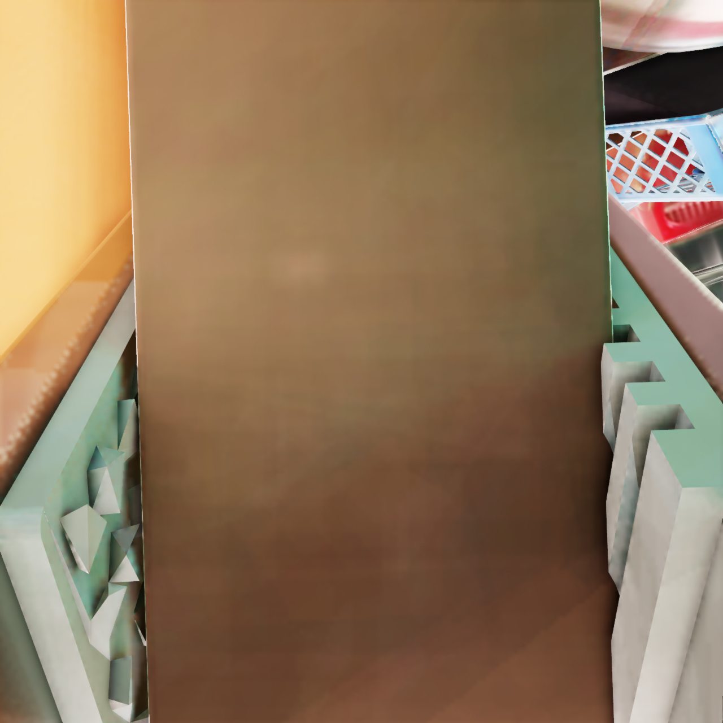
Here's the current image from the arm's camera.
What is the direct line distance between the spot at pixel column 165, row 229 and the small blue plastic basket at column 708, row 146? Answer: Close to 42.5 centimeters.
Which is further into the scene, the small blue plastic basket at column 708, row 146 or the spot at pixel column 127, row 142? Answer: The small blue plastic basket at column 708, row 146 is further.
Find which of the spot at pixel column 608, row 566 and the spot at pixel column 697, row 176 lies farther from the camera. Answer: The spot at pixel column 697, row 176 is farther.
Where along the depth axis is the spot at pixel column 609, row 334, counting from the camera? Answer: Approximately 4.3 centimeters.
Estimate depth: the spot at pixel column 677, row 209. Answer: Roughly 61.9 centimeters.
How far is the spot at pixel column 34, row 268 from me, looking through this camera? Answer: 7.6 centimeters.
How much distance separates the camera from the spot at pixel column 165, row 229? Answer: Depth: 4.4 centimeters.
